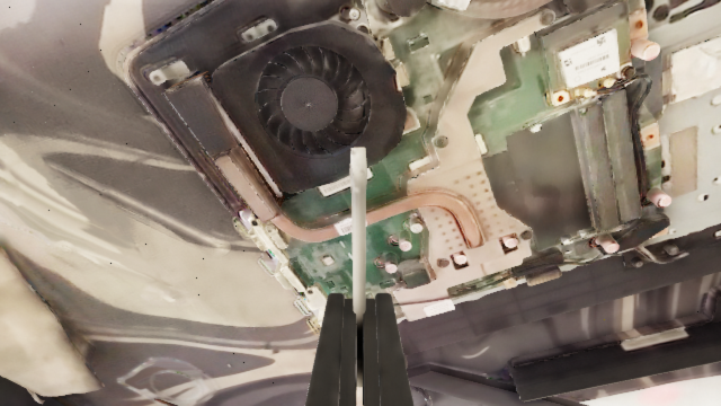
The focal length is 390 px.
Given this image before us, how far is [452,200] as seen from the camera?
17.5 centimetres

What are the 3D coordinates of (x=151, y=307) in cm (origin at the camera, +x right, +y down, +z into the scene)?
(-13.9, 6.9, 26.1)

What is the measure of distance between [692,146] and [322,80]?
0.537ft

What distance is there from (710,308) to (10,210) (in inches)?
16.33

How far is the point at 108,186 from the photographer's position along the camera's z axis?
0.691 ft

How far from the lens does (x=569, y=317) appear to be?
0.836 feet

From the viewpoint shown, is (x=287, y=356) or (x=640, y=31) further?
(x=287, y=356)

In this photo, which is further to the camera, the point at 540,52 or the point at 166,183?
the point at 166,183

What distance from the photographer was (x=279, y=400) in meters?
0.316

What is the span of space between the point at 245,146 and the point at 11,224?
6.62 inches

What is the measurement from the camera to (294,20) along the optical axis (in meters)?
0.152

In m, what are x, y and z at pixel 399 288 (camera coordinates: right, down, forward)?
(0.021, 0.046, 0.211)

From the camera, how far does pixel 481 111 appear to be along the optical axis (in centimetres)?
16.3

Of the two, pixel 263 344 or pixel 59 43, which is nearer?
pixel 59 43

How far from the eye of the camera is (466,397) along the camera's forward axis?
28.6cm

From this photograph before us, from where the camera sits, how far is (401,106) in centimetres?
15.5

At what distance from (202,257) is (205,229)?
22 mm
